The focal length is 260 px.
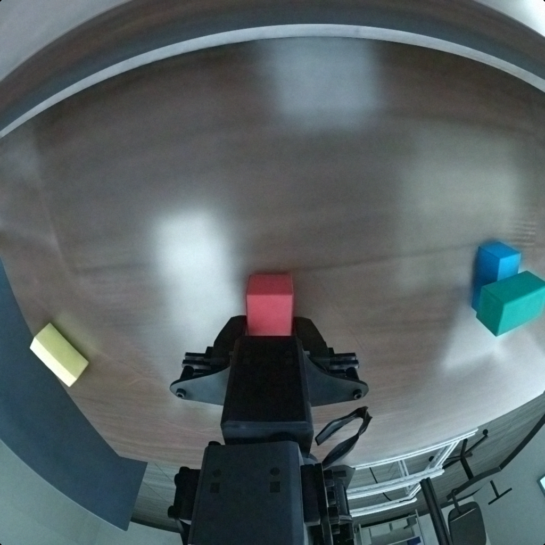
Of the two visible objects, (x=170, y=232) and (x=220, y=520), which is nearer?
(x=220, y=520)

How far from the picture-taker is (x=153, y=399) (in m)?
0.242

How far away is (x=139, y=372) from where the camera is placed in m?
0.225

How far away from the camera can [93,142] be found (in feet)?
0.468

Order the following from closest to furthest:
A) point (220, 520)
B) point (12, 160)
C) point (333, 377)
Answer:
point (220, 520) → point (333, 377) → point (12, 160)

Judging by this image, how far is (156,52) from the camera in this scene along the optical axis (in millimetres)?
119

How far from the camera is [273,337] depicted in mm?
109

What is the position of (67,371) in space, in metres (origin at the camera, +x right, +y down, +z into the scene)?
(-0.203, 0.098, 0.195)

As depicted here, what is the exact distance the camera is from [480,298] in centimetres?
15.6

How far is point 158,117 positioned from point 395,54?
0.532 feet

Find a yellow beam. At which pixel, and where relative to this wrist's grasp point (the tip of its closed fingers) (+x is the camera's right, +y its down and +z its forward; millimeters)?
[63,352], offset (-210, 45, 20)

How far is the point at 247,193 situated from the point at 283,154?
1.30 inches

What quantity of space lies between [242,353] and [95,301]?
0.171m

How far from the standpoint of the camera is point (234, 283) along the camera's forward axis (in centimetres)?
18.6

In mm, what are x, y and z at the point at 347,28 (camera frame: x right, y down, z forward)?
(47, -155, 113)

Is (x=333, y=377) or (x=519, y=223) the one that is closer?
(x=333, y=377)

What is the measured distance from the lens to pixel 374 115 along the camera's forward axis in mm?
139

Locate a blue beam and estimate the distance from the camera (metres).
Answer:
(494, 267), 0.154 metres

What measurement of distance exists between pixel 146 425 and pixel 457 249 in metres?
0.379

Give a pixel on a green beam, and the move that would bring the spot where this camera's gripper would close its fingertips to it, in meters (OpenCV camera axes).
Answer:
(524,289), offset (0.186, -0.024, -0.050)
